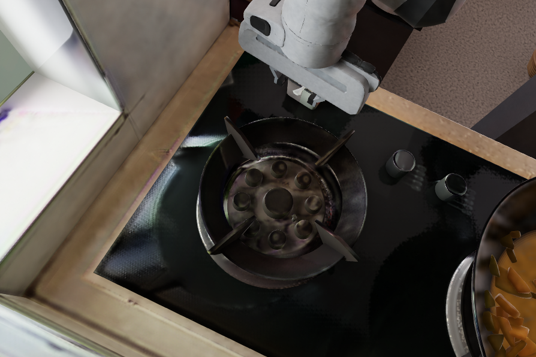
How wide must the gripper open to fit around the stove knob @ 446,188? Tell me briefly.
I'd put it at 50 millimetres.
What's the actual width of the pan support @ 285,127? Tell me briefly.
239 millimetres
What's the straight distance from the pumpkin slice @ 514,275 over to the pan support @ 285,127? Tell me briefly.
approx 366 millimetres
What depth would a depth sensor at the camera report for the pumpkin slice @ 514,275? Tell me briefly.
I'd say 471 millimetres.
